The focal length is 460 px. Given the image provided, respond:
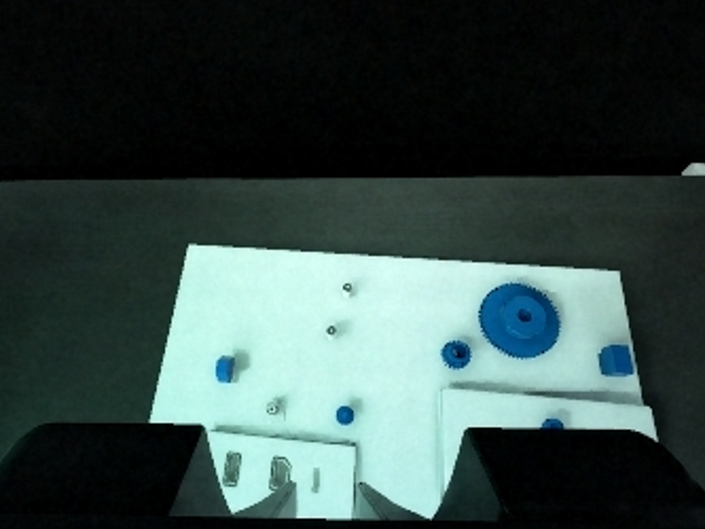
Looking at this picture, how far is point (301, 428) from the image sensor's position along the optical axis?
36.7cm

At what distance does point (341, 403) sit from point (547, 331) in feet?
0.57

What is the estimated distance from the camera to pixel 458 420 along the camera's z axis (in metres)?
0.36

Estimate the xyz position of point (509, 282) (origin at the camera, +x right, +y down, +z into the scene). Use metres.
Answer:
(0.133, 0.015, 0.415)

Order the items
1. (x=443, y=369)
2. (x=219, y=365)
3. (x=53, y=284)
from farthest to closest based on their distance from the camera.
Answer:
(x=53, y=284) → (x=443, y=369) → (x=219, y=365)

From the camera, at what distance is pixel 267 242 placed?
43.3cm

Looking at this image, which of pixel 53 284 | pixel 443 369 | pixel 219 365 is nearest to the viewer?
pixel 219 365

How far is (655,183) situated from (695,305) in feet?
0.39

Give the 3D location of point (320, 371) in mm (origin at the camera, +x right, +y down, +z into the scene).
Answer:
(-28, 88, 384)

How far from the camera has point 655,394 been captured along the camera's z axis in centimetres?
39.1

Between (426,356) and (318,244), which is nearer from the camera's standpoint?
(426,356)

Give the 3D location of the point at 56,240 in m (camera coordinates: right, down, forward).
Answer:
(-0.296, -0.024, 0.430)

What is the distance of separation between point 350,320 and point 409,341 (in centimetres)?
5.2

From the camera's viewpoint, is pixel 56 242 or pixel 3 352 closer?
pixel 3 352

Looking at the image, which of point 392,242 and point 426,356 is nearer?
point 426,356

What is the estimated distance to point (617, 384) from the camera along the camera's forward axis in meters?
0.39

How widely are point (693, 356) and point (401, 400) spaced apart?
0.24 metres

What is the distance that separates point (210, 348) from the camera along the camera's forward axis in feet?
1.27

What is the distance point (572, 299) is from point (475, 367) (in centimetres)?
10.4

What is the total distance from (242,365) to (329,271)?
11.1 centimetres

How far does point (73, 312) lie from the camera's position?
404mm

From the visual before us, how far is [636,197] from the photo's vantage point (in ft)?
1.50

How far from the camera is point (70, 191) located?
1.477 feet
